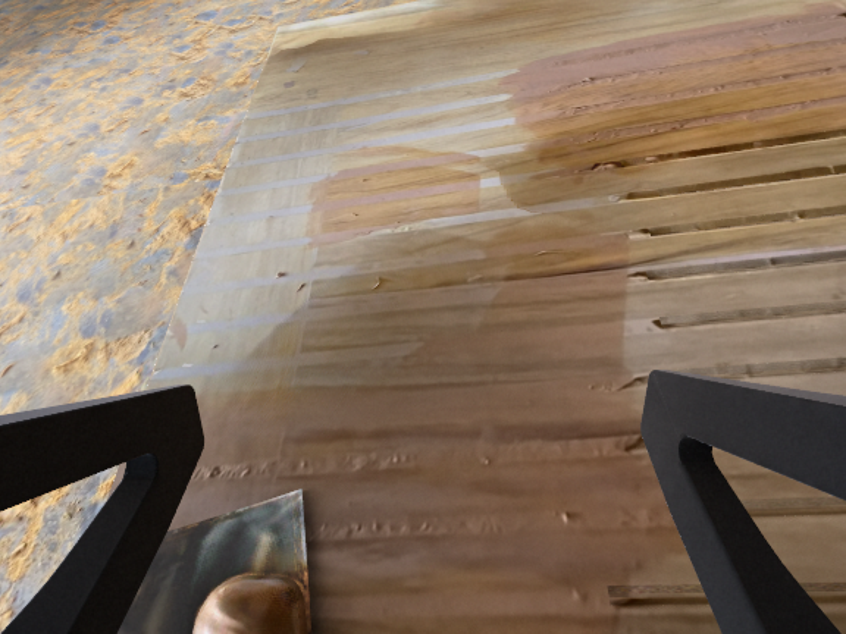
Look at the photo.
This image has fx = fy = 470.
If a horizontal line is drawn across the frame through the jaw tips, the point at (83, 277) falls above it.
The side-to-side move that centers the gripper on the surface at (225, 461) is 10.7 centimeters left.
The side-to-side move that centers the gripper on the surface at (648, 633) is 8.1 centimeters right.
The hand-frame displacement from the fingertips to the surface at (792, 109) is 22.9 centimeters right, 7.0 centimeters up and 25.0 centimeters forward.
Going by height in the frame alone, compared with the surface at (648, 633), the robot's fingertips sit higher.
